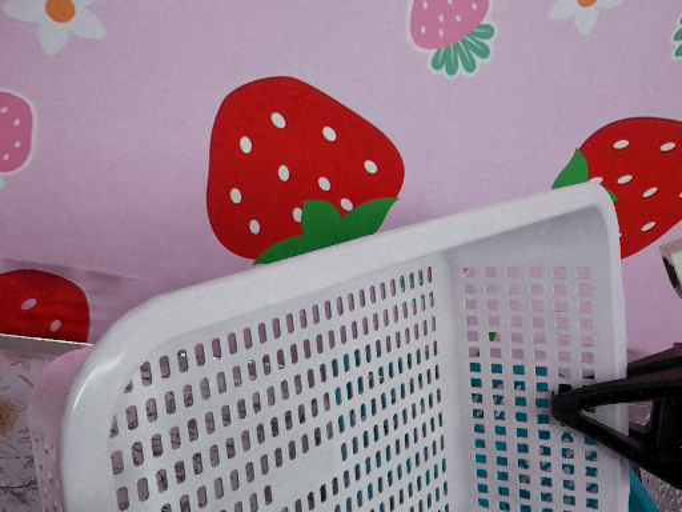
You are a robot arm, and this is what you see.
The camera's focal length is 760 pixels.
[INFO] estimated depth of the white plastic basket at 560,234: 43.8 cm
[INFO] estimated depth of the point at 135,320: 19.5 cm
[INFO] the point at 638,491 vs the point at 568,416 closest: the point at 568,416
[INFO] camera-to-point at 528,158 distance: 67.6 cm
[INFO] measured depth of the point at 65,264: 62.8 cm
[INFO] the point at 449,162 depth estimate: 65.8 cm
[INFO] the point at 301,131 distance to camera: 60.6 cm
